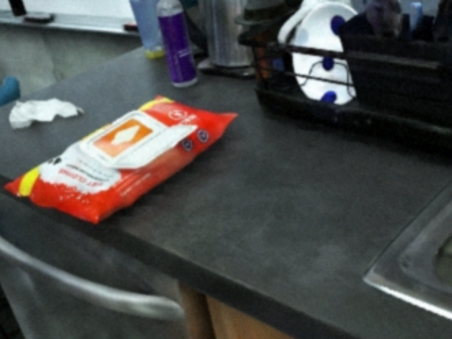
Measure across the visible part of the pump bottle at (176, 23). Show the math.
Real span ≈ 4.7 cm
Edges: (160, 28), (186, 21)
Span in the image = √((186 − 160)² + (28 − 21)²) = 27 px
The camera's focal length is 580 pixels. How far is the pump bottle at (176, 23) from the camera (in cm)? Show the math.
Distance from the camera = focal length × real span ÷ span in the image = 580 × 4.7 ÷ 27 = 101.0 cm
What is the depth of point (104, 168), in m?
0.723
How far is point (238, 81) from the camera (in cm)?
105.2
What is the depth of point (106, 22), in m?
1.819
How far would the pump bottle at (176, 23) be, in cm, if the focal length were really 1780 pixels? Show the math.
Distance from the camera = focal length × real span ÷ span in the image = 1780 × 4.7 ÷ 27 = 309.9 cm
